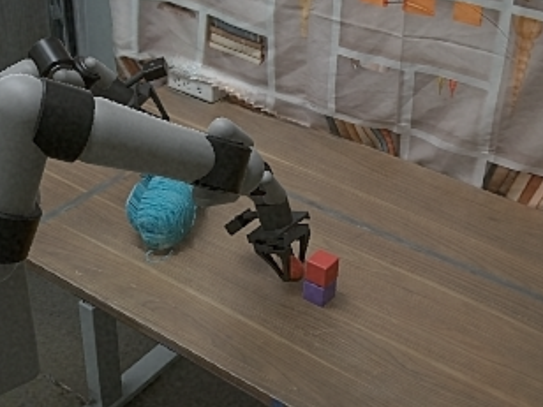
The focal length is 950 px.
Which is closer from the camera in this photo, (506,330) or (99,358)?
(506,330)

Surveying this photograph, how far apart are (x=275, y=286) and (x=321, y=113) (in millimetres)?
566

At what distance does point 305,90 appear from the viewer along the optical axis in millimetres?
2084

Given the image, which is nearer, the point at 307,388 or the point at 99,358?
the point at 307,388

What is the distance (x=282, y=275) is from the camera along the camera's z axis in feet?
5.336

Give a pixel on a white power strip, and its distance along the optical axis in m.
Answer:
[207, 96], 2.211 m

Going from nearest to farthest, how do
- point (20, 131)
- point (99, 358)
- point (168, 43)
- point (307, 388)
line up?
point (20, 131) < point (307, 388) < point (168, 43) < point (99, 358)

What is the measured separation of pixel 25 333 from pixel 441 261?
770 mm

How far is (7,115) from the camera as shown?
1043 millimetres

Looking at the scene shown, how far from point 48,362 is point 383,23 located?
1461mm

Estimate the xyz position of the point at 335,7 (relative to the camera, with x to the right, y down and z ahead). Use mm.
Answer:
(132, -400, 1938)

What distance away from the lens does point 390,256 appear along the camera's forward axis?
5.697 feet

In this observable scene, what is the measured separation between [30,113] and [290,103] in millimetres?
1140

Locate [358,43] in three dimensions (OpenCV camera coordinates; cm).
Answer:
(17.8, -32.8, 193.6)

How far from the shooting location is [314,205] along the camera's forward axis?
1.872 m

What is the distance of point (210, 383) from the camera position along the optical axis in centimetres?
268.1

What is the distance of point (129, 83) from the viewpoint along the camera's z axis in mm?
1717

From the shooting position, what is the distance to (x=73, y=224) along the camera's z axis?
179.7 centimetres
